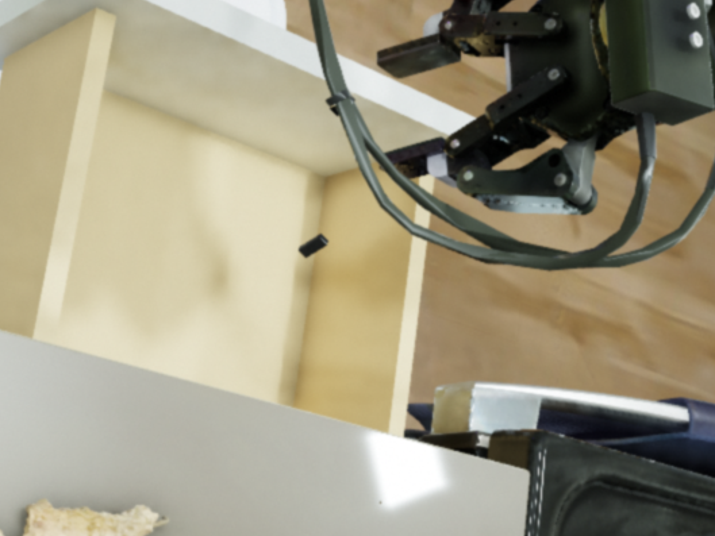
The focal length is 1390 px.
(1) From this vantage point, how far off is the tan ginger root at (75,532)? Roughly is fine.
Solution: 59cm
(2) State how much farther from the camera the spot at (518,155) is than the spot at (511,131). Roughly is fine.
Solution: 153cm
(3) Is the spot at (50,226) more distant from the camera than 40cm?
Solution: yes
